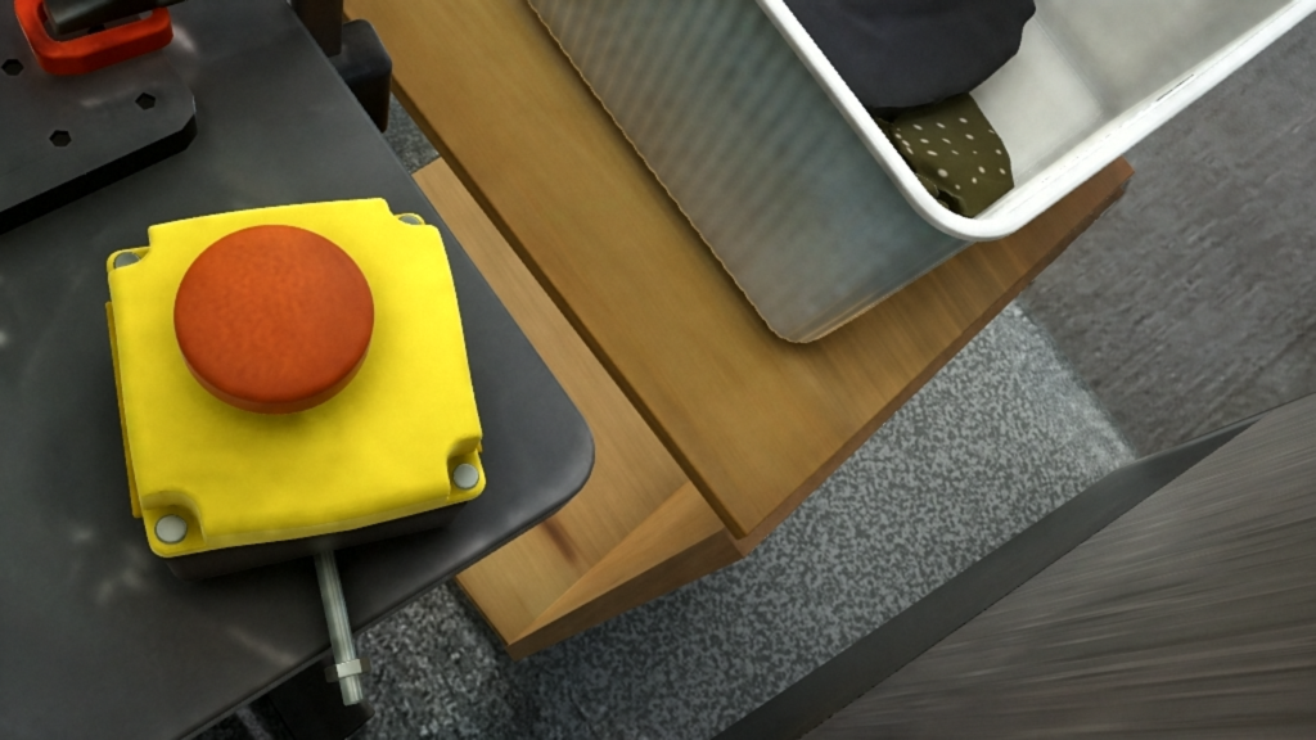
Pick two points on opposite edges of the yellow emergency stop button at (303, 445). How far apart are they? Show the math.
Actual span ~ 12.6 cm
Opposite edges: (272, 207), (334, 682)
Span in the image = sqrt((334 - 272)**2 + (682 - 207)**2) = 479 px
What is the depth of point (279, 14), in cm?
37.5
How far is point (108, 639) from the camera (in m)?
0.307
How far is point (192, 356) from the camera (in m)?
0.238
